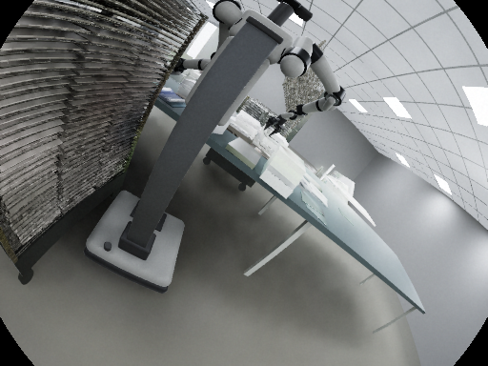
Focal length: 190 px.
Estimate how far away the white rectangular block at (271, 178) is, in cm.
98.4
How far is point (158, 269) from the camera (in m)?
0.810
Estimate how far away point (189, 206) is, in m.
1.601
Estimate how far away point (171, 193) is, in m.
0.609
